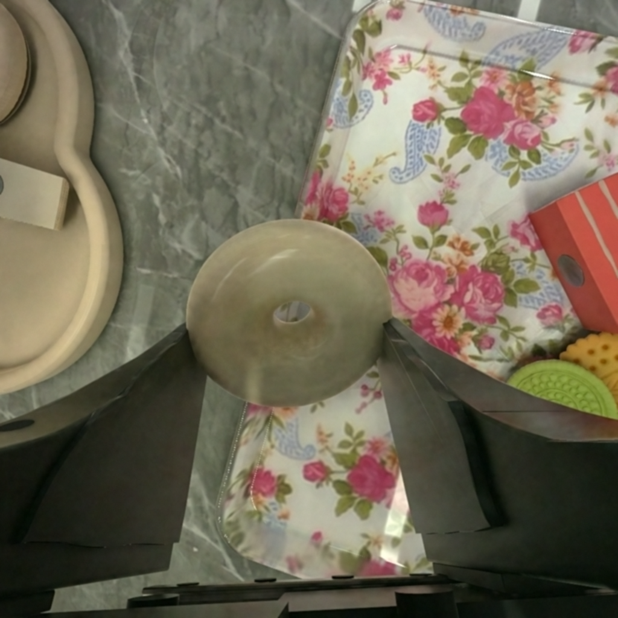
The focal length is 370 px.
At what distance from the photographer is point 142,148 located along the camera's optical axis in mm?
217

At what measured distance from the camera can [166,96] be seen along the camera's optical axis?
0.215 m

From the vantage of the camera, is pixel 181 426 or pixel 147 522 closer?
pixel 147 522

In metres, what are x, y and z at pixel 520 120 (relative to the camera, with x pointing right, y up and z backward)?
(0.108, 0.096, -0.190)

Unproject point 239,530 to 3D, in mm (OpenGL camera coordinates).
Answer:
(-38, -122, -205)

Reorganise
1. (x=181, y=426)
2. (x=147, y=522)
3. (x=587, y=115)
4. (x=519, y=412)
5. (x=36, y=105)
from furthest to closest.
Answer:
(x=36, y=105)
(x=587, y=115)
(x=181, y=426)
(x=147, y=522)
(x=519, y=412)

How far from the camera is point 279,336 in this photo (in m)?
0.128

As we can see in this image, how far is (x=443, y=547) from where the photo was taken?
0.091 meters

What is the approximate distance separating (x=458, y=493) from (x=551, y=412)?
0.078 feet

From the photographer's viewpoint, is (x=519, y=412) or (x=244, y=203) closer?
(x=519, y=412)

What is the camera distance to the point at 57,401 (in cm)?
8.1

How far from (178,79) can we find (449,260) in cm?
18.3

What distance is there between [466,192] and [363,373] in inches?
4.75

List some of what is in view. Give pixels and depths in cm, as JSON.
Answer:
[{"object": "white cake slice", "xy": [25, 195], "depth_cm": 18.6}, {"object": "white donut", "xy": [336, 320], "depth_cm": 12.3}]

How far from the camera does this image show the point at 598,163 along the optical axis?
0.187 meters

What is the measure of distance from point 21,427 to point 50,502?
0.015 meters

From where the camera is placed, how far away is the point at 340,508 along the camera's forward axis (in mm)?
209

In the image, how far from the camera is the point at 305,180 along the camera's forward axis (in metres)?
0.187
